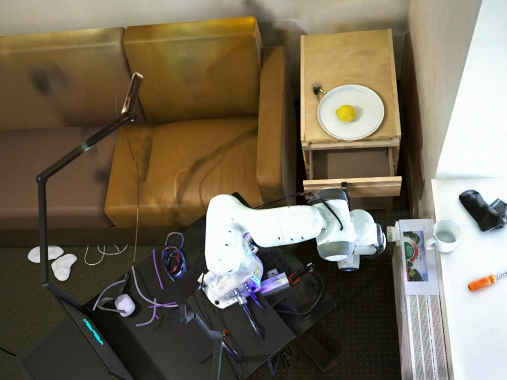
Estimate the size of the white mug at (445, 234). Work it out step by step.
Physical size: about 12.0 cm
Edges: (437, 250), (453, 220)
Size in the image = sqrt((453 - 437)^2 + (250 - 220)^2) = 34 px
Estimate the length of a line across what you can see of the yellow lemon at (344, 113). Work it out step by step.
Physical size: about 7.5 cm
Edges: (336, 113), (355, 113)
Size in the image = 355 - 336 = 19 px
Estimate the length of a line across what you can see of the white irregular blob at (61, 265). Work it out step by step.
Physical size: about 13.8 cm
Edges: (56, 277), (67, 253)
Size in the image = sqrt((67 - 56)^2 + (277 - 253)^2) = 26 px
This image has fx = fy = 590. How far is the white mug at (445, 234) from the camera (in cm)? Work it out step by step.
Depth = focal length * physical size / size in the image = 590 * 12.0 / 34 = 208.2 cm
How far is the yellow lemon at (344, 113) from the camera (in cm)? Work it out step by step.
Depth = focal length * physical size / size in the image = 590 * 7.5 / 19 = 232.9 cm
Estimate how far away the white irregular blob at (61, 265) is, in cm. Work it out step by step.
Depth = focal length * physical size / size in the image = 590 * 13.8 / 26 = 313.2 cm
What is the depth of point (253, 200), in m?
2.589
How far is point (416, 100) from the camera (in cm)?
254.5
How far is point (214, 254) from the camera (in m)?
1.702
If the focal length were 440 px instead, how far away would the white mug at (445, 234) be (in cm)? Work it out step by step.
Depth = focal length * physical size / size in the image = 440 * 12.0 / 34 = 155.3 cm
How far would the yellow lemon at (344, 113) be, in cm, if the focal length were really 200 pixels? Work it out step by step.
Depth = focal length * physical size / size in the image = 200 * 7.5 / 19 = 78.9 cm
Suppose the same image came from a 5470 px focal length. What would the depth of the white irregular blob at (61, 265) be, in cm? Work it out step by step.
Depth = focal length * physical size / size in the image = 5470 * 13.8 / 26 = 2903.3 cm
